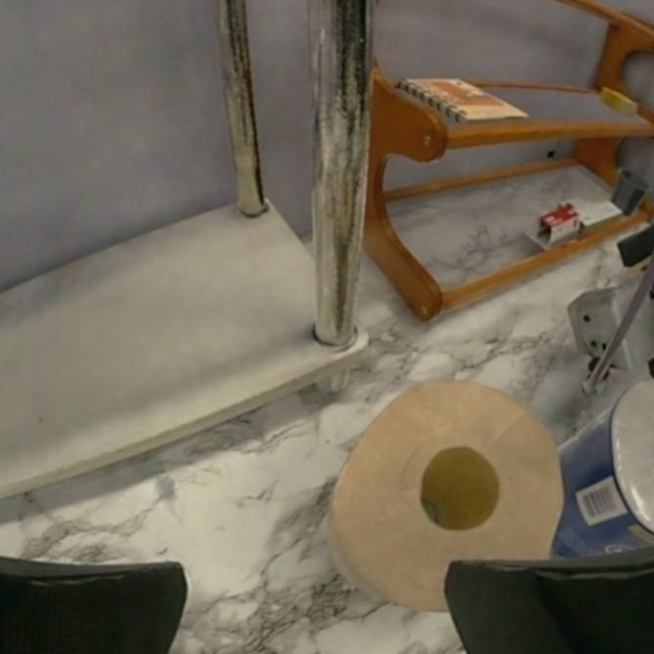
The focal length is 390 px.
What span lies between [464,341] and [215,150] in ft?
0.94

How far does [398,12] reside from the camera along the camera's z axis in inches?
11.48

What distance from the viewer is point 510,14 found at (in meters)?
0.34

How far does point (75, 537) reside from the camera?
0.726 feet

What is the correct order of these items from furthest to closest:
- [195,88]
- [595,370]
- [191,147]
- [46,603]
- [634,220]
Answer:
[634,220] > [191,147] > [195,88] > [595,370] > [46,603]

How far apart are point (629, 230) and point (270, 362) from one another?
555 millimetres

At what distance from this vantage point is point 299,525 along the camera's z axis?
243mm

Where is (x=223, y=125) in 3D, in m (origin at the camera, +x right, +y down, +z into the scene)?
(-0.093, -0.180, 0.308)

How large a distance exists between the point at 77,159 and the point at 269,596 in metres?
0.36

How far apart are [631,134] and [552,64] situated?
195mm

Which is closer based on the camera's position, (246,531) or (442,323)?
(246,531)

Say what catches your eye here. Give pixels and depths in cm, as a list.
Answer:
- brown paper towel roll [510, 491]: 15.7 cm
- spiral notebook [487, 108]: 27.9 cm

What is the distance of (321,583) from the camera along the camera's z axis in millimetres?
219

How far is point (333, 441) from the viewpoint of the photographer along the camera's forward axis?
0.28 metres

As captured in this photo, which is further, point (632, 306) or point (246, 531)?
point (246, 531)

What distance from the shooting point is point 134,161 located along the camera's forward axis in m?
0.29

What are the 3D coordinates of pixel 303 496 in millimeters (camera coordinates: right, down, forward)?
(-16, 119, 256)

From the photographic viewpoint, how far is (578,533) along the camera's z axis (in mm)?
193
